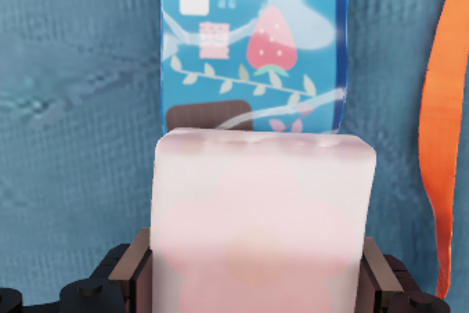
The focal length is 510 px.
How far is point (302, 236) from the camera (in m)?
0.131
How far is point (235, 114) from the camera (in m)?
0.156
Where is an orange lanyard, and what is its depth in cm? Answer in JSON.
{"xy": [437, 130], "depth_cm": 18.8}
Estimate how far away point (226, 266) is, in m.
0.132
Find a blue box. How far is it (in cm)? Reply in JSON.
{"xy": [281, 7], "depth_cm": 14.8}
